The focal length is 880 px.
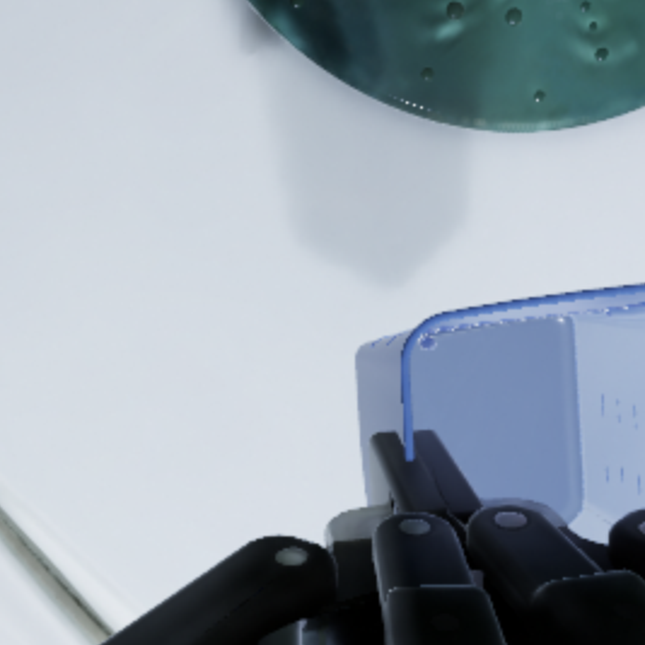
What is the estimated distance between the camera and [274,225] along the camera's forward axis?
292mm

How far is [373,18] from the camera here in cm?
28.3

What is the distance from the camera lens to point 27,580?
0.997 ft

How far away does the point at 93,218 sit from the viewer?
0.280 m

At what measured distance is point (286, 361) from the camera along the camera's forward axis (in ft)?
0.973

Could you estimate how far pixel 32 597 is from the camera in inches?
11.97

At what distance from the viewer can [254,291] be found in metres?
0.292

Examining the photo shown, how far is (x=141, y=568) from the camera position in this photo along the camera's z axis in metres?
0.298
